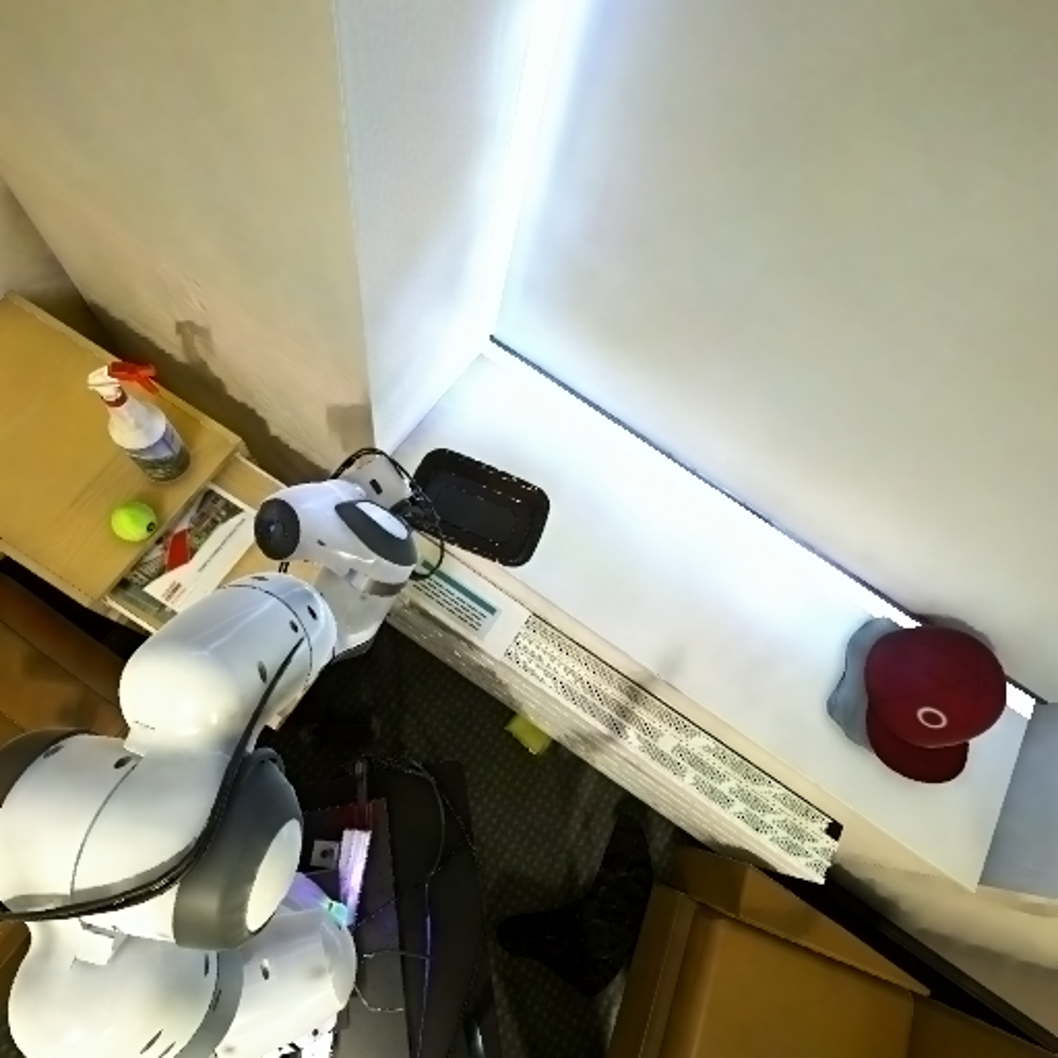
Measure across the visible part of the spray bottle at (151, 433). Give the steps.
True size ≈ 8.3 cm
Edges: (128, 454), (167, 420)
Apparent size = √((167 - 128)² + (454 - 420)²) = 52 px
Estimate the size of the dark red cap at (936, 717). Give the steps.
True size ≈ 28.2 cm
Edges: (936, 626), (936, 783)
Apparent size = 783 - 626 = 157 px
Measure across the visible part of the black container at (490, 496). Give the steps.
True size ≈ 14.1 cm
Edges: (460, 547), (493, 467)
Apparent size = √((493 - 460)² + (547 - 467)²) = 87 px
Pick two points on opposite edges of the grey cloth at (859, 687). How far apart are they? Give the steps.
True size ≈ 24.1 cm
Edges: (847, 739), (877, 618)
Apparent size = √((877 - 847)² + (739 - 618)²) = 125 px
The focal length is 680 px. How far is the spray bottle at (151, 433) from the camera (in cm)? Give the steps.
Depth = focal length × true size / apparent size = 680 × 8.3 / 52 = 108.5 cm
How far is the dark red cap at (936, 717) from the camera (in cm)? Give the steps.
Depth = focal length × true size / apparent size = 680 × 28.2 / 157 = 122.1 cm
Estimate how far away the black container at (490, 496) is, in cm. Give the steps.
Depth = focal length × true size / apparent size = 680 × 14.1 / 87 = 110.2 cm
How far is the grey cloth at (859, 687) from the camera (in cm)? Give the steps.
Depth = focal length × true size / apparent size = 680 × 24.1 / 125 = 131.1 cm
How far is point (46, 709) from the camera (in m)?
1.115
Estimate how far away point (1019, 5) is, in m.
0.560
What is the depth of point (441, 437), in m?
1.308
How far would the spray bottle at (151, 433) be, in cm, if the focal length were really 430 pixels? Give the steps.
Depth = focal length × true size / apparent size = 430 × 8.3 / 52 = 68.6 cm
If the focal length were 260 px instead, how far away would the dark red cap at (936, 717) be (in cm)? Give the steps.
Depth = focal length × true size / apparent size = 260 × 28.2 / 157 = 46.7 cm
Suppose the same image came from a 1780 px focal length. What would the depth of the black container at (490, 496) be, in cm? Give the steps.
Depth = focal length × true size / apparent size = 1780 × 14.1 / 87 = 288.5 cm
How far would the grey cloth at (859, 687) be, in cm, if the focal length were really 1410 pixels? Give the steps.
Depth = focal length × true size / apparent size = 1410 × 24.1 / 125 = 271.8 cm
